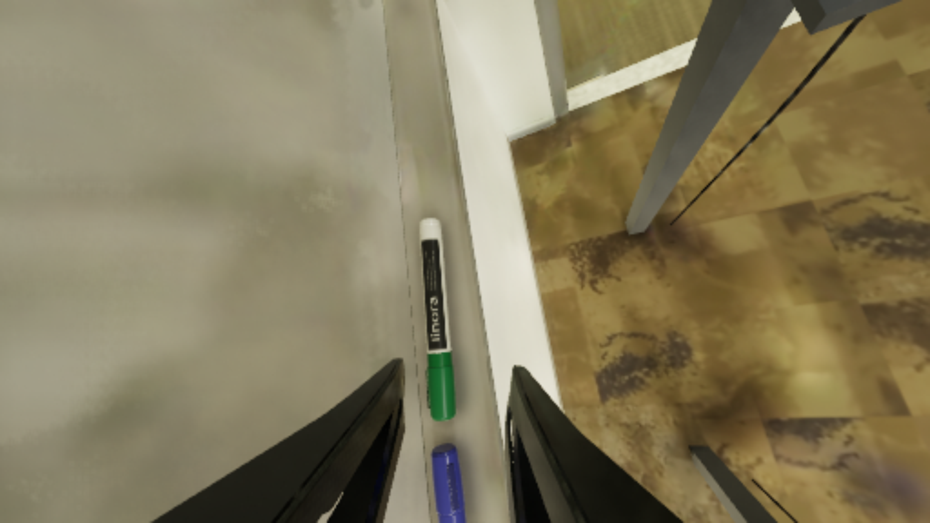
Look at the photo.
Q: The marker at x=436, y=266 — how far ahead of the fingertips along the approach axis?
A: About 11 centimeters
Q: Tell me whether the jaws would still fall short of point x=838, y=9 once pushed 5.5 centimeters along their axis. True or false?
A: True
Q: Whether the marker at x=436, y=266 is to the gripper's right. True or false?
A: False
Q: how much do we shift the wrist sideways to center the fingers on point x=838, y=9
A: 19 centimeters right
Q: Are your fingers closer to point x=841, y=9 or point x=444, y=478?
A: Point x=444, y=478
Q: Tell me whether the hand should shift up or down, as the wrist camera sees it, to point at point x=838, y=9.
A: Up
